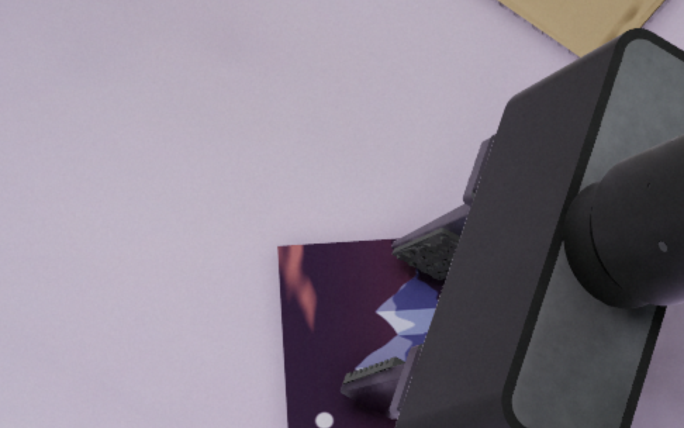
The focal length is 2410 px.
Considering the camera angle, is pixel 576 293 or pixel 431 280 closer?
pixel 576 293

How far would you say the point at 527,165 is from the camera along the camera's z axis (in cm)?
79.9

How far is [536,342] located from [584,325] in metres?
0.02

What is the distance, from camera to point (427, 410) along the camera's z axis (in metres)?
0.78

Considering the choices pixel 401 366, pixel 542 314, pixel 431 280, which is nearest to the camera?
pixel 542 314

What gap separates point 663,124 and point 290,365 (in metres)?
0.19

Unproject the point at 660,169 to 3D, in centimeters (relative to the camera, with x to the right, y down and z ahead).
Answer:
(9.4, -1.3, 70.6)

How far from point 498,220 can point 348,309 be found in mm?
126

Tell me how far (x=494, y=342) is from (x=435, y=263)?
0.14 meters

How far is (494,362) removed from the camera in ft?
2.45

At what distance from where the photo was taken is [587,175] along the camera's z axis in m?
0.76

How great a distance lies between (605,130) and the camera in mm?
771

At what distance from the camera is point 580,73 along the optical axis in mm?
795

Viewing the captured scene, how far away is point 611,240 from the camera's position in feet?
2.38

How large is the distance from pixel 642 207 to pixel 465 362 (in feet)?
0.29

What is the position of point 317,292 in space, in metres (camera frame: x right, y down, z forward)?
(-0.009, 0.030, 0.912)

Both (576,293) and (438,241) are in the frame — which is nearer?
(576,293)

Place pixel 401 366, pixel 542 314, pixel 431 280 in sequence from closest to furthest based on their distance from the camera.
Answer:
pixel 542 314
pixel 401 366
pixel 431 280

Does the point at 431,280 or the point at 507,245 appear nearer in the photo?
the point at 507,245

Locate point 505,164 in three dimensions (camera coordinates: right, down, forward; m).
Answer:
(0.056, -0.017, 0.817)

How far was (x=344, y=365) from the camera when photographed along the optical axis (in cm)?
89.9

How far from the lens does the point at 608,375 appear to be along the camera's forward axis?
2.463ft

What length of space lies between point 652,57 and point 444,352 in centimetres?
11.8
